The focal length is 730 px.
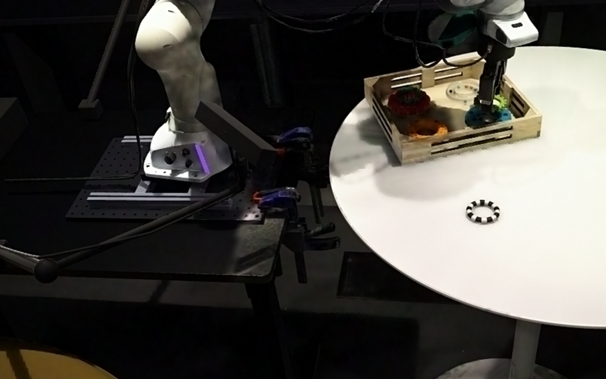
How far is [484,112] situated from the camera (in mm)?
1526

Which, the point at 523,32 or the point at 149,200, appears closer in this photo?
the point at 523,32

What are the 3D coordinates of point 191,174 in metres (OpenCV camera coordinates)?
(-0.245, -0.032, 1.591)

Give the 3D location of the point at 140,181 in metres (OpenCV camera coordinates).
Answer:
(-0.379, -0.018, 1.686)

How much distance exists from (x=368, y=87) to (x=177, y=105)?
1.446 feet

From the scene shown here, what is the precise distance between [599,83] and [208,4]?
35.61 inches

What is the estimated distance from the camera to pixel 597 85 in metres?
1.67

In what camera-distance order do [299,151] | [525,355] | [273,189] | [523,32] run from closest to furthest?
[523,32] < [273,189] < [299,151] < [525,355]

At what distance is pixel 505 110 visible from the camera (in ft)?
5.16

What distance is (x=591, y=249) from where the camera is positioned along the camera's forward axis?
49.88 inches

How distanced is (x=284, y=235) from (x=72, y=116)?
783mm

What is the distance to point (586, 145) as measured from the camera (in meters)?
1.50

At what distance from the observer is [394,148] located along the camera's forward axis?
5.053 ft

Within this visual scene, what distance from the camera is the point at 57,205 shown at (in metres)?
1.68

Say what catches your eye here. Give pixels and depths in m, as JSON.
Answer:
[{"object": "clear ring", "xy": [462, 97], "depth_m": 1.644}, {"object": "red ring", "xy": [401, 109], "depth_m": 1.628}]

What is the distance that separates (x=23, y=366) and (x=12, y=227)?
30.8 cm

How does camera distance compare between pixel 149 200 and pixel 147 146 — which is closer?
pixel 149 200

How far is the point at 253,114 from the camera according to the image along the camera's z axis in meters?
1.88
